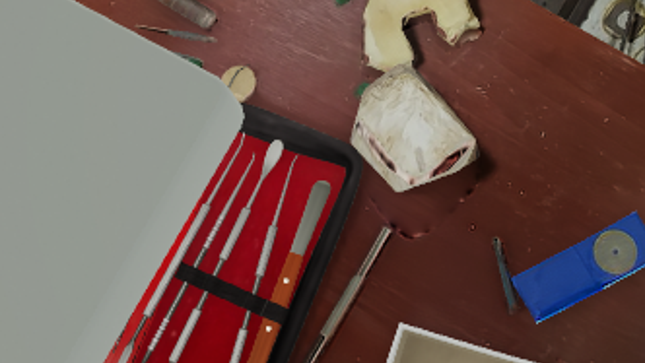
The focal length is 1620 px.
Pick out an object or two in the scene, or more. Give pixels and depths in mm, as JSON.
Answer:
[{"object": "white plaster block", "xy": [399, 148], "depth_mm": 920}, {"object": "tool pouch", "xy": [321, 158], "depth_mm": 954}]

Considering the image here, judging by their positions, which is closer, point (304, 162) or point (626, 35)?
point (304, 162)

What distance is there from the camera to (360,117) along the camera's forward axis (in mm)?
932

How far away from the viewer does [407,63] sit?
0.956m

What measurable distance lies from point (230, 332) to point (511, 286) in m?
0.165

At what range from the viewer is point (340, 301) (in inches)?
37.01

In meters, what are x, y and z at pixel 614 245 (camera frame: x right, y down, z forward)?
(0.169, 0.038, 0.929)

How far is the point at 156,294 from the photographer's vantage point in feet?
3.114

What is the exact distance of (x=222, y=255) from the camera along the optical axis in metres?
0.949

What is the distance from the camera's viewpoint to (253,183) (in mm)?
960

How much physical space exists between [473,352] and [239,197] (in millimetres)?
165

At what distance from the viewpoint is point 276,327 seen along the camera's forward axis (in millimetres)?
936

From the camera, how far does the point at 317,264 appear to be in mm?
938

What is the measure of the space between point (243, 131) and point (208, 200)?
0.046 meters

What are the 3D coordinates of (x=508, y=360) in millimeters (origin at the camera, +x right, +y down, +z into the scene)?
(102, 99, 893)

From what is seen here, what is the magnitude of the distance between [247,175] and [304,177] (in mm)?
33
